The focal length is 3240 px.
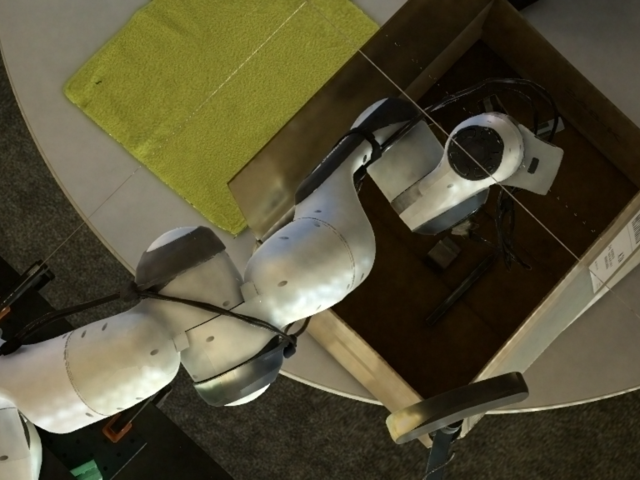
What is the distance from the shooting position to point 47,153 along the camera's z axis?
4.46 metres

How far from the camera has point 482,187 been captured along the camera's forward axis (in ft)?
13.24

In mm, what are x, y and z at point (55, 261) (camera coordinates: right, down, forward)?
(-422, 34, 5168)

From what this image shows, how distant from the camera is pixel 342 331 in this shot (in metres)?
4.22

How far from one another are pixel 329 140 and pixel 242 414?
42.09 inches

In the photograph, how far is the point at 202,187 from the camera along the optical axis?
446.0 centimetres

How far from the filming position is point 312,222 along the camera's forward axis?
3.84 m

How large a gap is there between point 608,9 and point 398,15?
1.799 ft

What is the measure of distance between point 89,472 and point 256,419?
35.84 inches

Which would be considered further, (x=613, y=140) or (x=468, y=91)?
(x=613, y=140)

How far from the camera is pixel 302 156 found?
13.545 feet

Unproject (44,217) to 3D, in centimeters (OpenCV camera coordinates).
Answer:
(-44.0, -3.5, 517.9)

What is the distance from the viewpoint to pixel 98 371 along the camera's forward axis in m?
3.75

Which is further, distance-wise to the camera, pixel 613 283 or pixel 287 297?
pixel 613 283

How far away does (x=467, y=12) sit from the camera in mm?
4223

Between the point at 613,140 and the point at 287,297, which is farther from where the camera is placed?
the point at 613,140

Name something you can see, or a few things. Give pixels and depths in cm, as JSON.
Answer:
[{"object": "slender pointed rod", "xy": [464, 287], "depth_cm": 443.9}, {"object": "stepped metal block", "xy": [447, 246], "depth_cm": 445.7}]

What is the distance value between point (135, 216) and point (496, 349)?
20.80 inches
